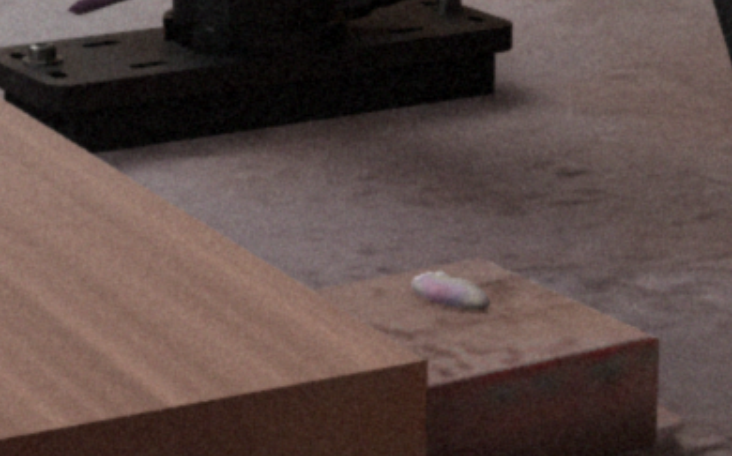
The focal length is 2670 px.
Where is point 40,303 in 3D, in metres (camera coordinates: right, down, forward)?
(-0.074, 0.017, 0.606)

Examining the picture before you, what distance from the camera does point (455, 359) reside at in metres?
0.662

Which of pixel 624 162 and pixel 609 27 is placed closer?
pixel 624 162

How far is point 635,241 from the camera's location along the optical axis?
859 mm

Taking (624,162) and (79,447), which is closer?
(79,447)

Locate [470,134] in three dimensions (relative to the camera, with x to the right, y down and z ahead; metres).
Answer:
(0.039, -0.035, 0.989)

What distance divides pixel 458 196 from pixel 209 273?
29.1cm

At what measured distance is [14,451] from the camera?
529mm

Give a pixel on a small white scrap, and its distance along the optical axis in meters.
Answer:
[458, 291], 0.698 meters

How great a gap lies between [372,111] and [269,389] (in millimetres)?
474

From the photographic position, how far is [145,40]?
1017 mm

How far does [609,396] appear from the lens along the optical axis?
2.205 ft

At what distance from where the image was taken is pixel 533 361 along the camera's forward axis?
660mm

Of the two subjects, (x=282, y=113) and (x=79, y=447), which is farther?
(x=282, y=113)

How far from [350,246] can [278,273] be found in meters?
0.227

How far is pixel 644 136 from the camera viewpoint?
3.232 feet

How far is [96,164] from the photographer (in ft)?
2.350

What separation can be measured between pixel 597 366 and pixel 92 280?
0.433ft
